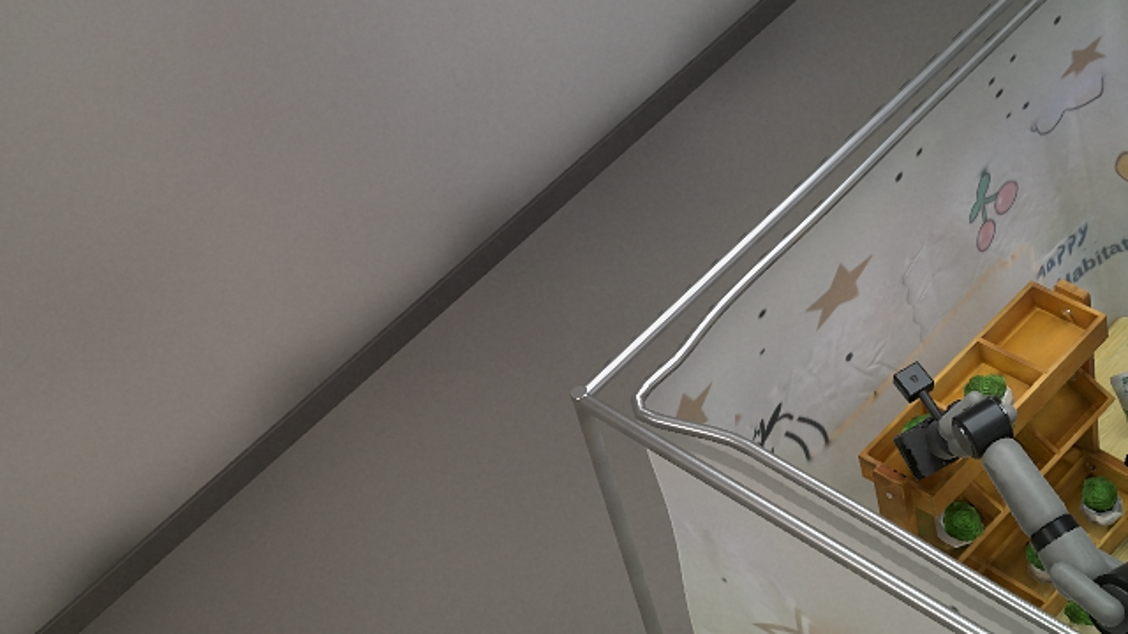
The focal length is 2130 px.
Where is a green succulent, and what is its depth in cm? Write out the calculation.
Position in the image: (949, 523)
Edges: (941, 540), (976, 509)
Apparent size = √((976 - 941)² + (540 - 509)²) = 47 px
True size ≈ 6.7 cm
Distance from the camera = focal length · true size / apparent size = 2130 · 6.7 / 47 = 303.6 cm
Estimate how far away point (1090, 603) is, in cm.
260.6
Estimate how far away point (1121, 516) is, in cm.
325.5
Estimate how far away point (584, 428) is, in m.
2.70
